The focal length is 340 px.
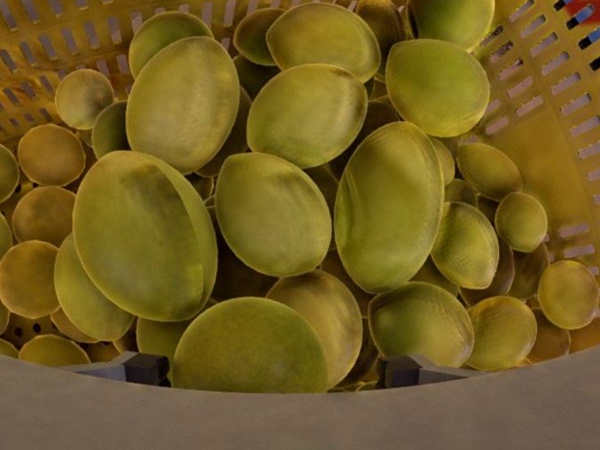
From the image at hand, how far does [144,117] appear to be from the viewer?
131 mm

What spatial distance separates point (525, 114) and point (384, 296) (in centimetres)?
18.6

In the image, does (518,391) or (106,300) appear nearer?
(518,391)

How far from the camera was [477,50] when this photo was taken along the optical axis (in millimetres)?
235

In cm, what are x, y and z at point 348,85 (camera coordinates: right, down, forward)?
(2.1, -6.0, 13.8)

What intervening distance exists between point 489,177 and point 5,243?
324 millimetres

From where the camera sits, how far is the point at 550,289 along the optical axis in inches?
7.11

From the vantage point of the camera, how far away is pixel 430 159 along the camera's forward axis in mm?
139

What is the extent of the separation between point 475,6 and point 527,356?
0.797ft

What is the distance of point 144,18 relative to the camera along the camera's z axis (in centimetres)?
17.0

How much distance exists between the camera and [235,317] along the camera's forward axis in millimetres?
95

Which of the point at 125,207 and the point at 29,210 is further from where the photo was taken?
the point at 29,210

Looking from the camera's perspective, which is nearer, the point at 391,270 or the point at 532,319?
the point at 391,270

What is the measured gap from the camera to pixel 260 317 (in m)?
0.10

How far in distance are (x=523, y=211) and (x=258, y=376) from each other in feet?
0.63

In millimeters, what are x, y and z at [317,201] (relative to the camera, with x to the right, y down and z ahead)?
(7, -9, 134)

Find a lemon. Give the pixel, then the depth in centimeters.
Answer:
[266, 194], 12.5 centimeters

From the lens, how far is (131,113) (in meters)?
0.13
